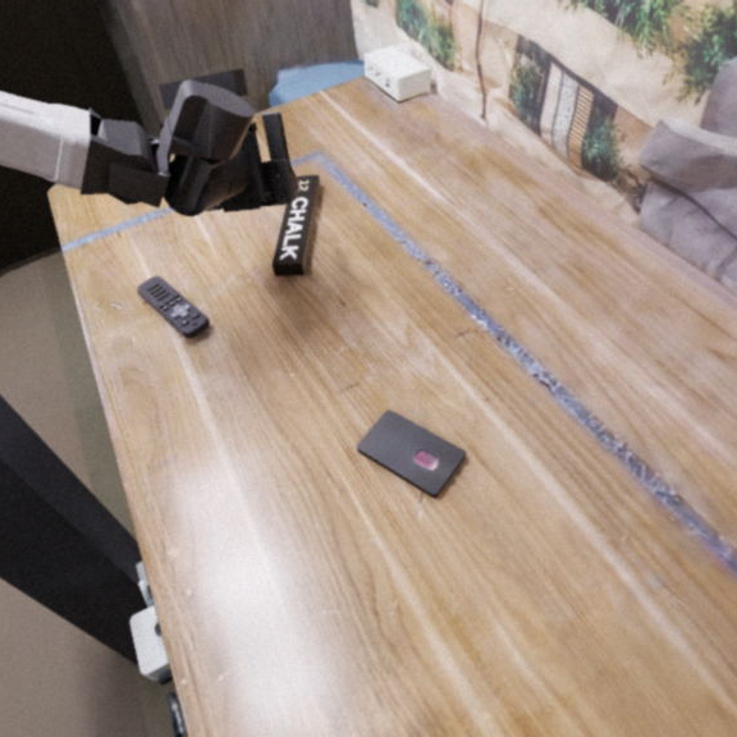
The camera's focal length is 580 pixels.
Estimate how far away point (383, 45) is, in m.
1.245
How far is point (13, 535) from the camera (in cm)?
86.5
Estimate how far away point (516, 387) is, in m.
0.653
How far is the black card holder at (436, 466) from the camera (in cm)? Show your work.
Actual size ≈ 10.2 cm
Edges: (371, 427), (452, 477)
Size in pixels = √((452 − 371)² + (477 − 427)²) = 95 px
Distance = focal length × actual size / size in pixels = 580 × 10.2 / 95 = 62.3 cm
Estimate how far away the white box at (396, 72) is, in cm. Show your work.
Actual size ≈ 8.7 cm
Edges: (383, 92), (409, 54)
Size in pixels = √((409 − 383)² + (92 − 54)²) = 46 px
Distance = focal length × actual size / size in pixels = 580 × 8.7 / 46 = 109.7 cm
